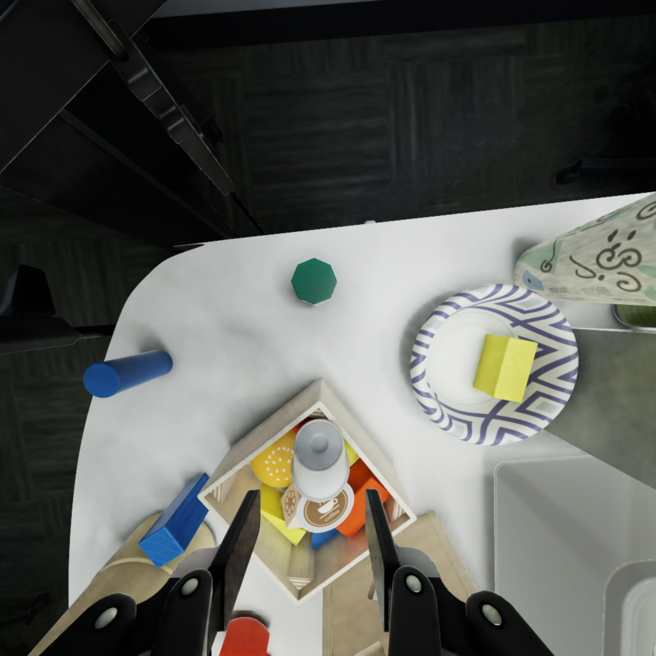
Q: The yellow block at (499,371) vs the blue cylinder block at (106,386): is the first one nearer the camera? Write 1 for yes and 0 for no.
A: 0
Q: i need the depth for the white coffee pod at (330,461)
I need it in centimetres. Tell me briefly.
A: Approximately 14.2 centimeters.
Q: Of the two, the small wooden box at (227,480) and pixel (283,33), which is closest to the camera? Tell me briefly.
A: Closer: the small wooden box at (227,480)
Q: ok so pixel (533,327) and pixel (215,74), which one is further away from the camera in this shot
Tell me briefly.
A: pixel (215,74)
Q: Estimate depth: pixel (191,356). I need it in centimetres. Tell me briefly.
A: Roughly 22.4 centimeters.
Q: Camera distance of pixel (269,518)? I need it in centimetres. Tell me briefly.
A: Approximately 20.4 centimeters.
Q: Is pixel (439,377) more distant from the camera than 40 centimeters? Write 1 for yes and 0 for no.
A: 0
